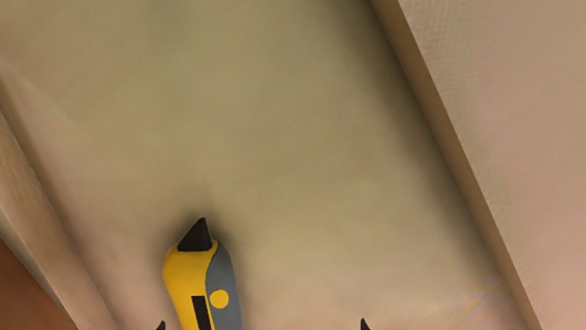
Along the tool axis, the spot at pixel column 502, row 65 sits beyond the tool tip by 0.01 m.
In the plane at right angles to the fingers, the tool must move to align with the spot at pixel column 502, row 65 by 0.07 m to the right and 0.08 m up.
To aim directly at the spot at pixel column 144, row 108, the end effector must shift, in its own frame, up.
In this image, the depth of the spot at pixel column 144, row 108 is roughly 0.10 m.
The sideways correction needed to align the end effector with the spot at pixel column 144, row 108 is 0.05 m to the left.
